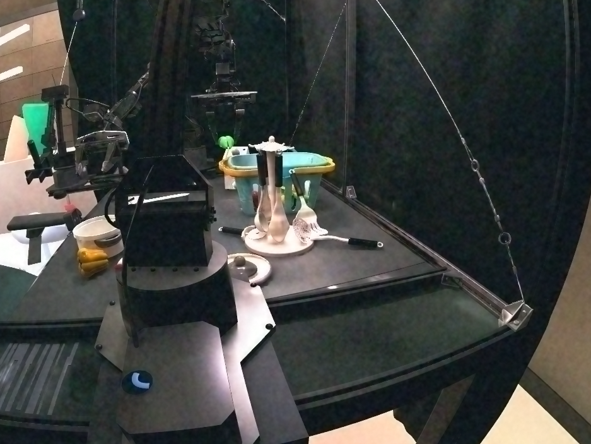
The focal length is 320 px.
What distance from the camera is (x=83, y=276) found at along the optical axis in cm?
49.3

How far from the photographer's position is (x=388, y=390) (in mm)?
293

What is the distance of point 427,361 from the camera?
309 mm

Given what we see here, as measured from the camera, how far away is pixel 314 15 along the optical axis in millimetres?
972

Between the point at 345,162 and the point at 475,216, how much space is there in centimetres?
45.4

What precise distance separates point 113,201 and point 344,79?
796 millimetres

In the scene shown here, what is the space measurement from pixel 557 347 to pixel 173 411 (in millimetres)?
1344

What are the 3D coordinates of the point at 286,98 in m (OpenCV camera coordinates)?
(-0.038, -0.526, 1.301)

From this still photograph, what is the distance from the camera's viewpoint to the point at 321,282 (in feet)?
1.651

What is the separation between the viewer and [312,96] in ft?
3.591

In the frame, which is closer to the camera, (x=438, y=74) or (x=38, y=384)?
(x=38, y=384)

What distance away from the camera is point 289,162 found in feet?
2.911

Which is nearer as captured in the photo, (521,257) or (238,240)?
(521,257)

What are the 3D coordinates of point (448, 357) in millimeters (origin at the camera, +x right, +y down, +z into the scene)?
(175, 155, 319)

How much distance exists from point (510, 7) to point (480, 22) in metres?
0.063

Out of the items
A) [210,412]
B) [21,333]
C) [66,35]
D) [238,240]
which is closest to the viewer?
[210,412]

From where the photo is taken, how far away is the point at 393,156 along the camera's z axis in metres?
0.672
